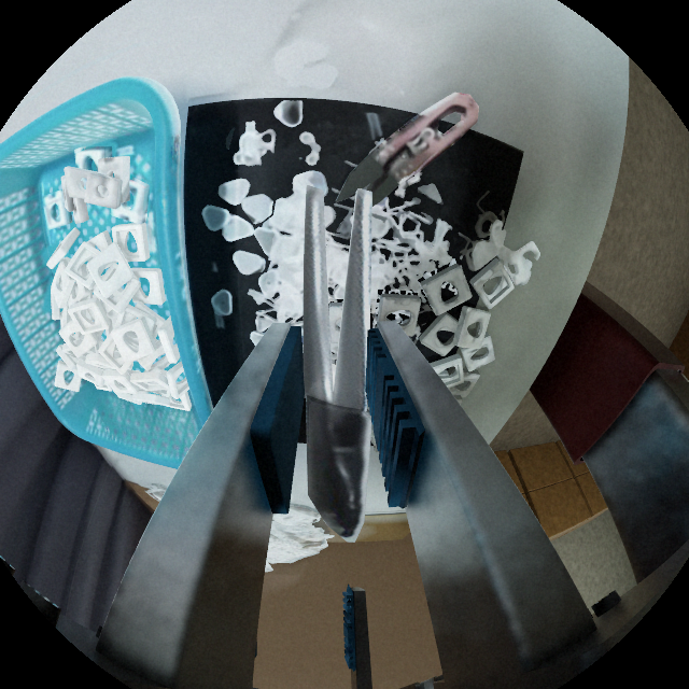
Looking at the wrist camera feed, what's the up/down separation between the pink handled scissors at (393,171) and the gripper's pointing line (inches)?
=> 2.9 inches up
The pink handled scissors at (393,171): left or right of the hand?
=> Right
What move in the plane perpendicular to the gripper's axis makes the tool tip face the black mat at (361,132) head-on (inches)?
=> 0.6 inches right and 3.9 inches up
